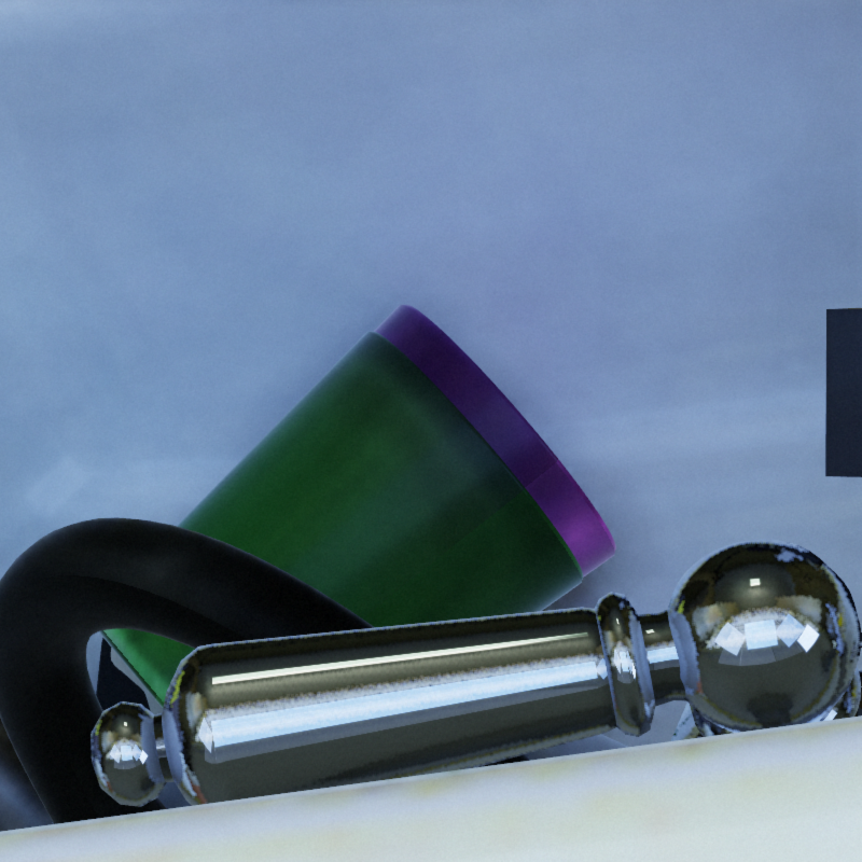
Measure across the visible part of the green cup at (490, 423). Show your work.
True size ≈ 7.3 cm
Edges: (394, 309), (607, 560)
Apparent size = √((607 - 394)² + (560 - 309)²) = 329 px
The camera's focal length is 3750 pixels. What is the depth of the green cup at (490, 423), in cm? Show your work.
Depth = focal length × true size / apparent size = 3750 × 7.3 / 329 = 83.2 cm
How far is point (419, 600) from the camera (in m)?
0.82
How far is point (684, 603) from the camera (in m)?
0.39
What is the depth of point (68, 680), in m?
0.66
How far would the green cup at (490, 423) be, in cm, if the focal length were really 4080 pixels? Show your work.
Depth = focal length × true size / apparent size = 4080 × 7.3 / 329 = 90.5 cm
